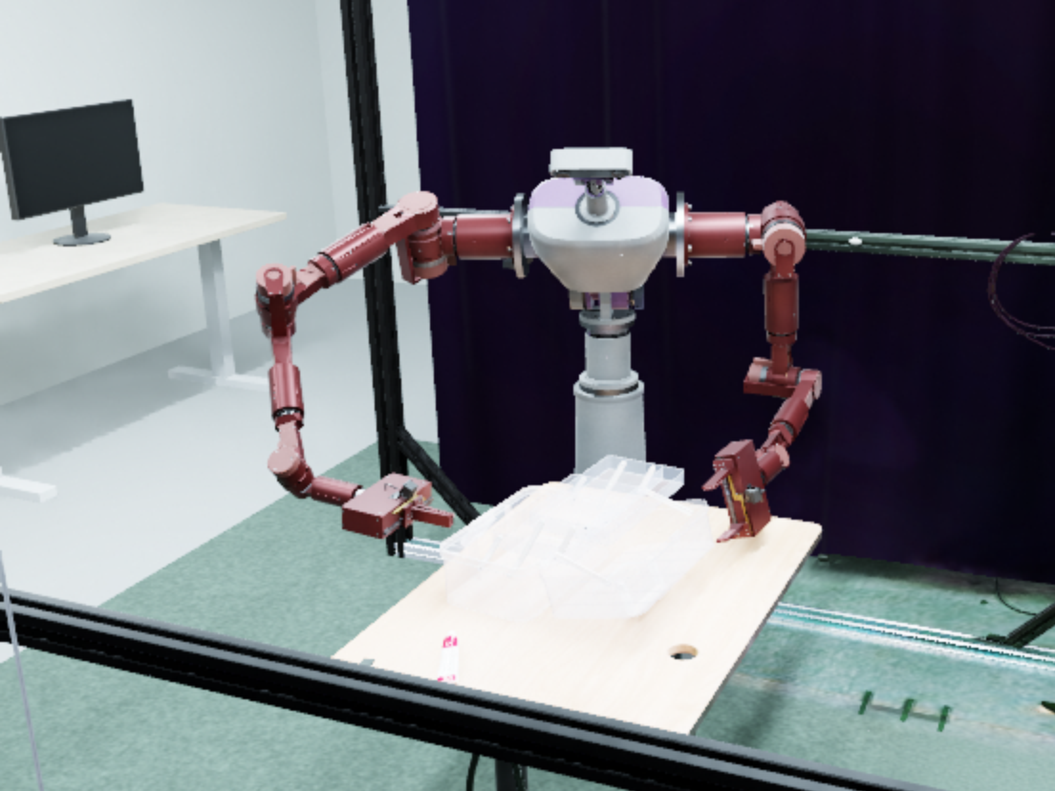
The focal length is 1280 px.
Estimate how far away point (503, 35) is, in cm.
363.7
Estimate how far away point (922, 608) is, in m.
3.392
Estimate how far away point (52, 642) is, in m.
1.288
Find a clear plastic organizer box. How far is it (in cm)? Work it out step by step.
Location: (515, 568)
Edges: (447, 602), (707, 503)
Span in pixels = √((707 - 447)² + (602 - 503)²) = 278 px
Physical span ≈ 48.1 cm
Distance = focal length · physical span / span in pixels = 1280 · 48.1 / 278 = 221.5 cm
